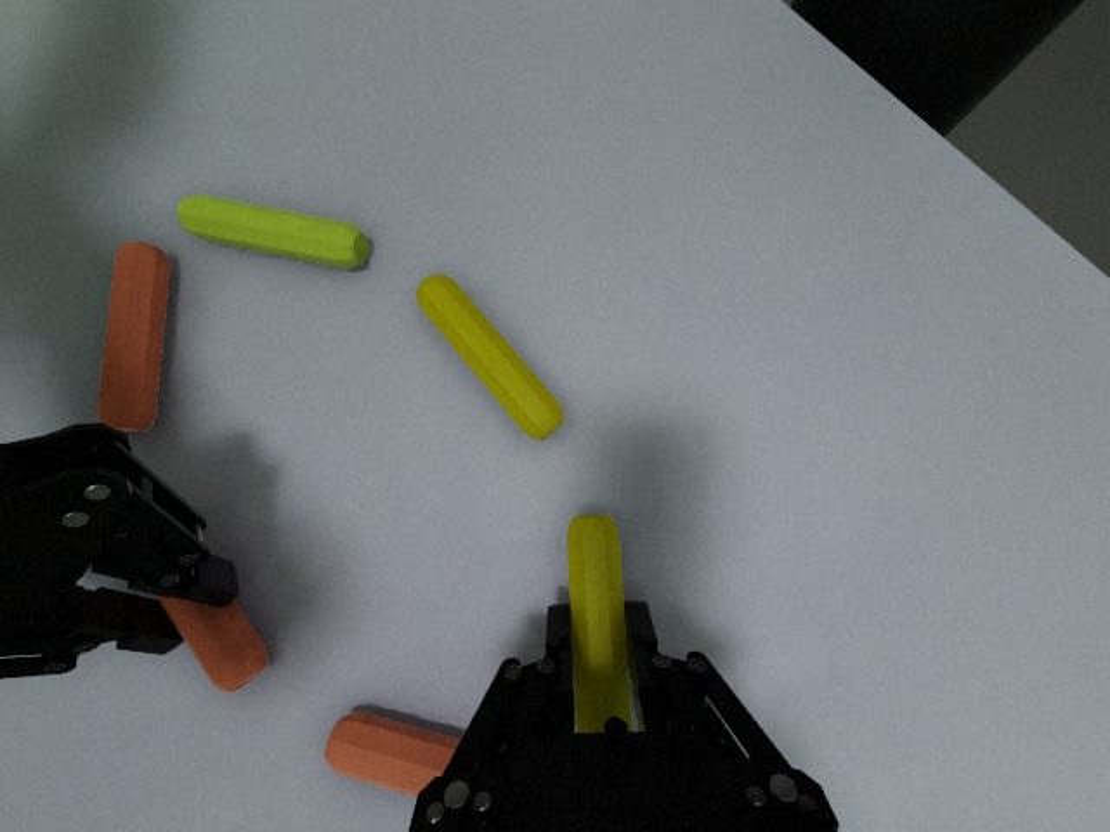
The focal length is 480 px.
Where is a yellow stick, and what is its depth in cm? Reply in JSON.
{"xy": [481, 357], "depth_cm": 19.2}
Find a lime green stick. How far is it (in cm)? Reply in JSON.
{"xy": [202, 214], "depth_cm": 20.9}
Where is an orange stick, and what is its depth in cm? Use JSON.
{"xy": [124, 380], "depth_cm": 19.9}
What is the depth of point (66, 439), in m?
0.14
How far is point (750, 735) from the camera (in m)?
0.12
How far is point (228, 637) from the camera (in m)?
0.18
